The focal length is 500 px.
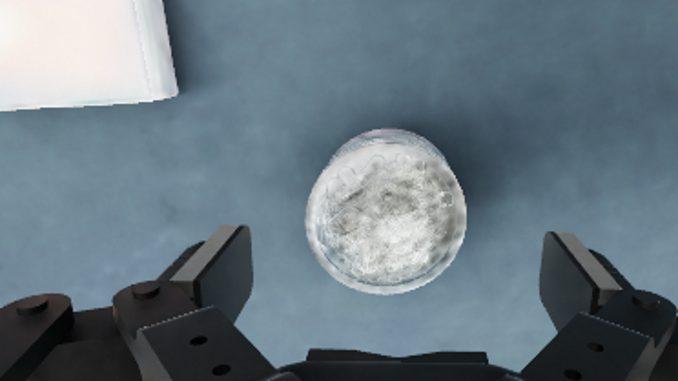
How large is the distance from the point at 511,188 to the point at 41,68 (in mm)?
188

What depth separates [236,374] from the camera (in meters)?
0.073

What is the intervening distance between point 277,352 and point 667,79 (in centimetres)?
21.5

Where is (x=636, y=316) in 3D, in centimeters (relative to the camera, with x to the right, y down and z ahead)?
(5.9, 2.4, 9.0)

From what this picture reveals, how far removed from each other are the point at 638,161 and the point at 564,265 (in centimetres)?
11.4

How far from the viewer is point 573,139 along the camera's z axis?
203 millimetres

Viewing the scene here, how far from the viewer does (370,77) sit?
0.207 m

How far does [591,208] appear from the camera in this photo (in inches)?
8.30

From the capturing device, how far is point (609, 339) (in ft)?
0.246

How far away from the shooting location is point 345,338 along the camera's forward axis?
0.243 meters

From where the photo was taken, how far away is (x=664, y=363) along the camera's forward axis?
9.0cm

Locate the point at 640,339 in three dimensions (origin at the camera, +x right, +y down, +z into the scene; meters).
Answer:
(0.049, 0.024, 0.075)

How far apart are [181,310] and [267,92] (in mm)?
130

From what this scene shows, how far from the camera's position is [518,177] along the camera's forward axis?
21.1cm
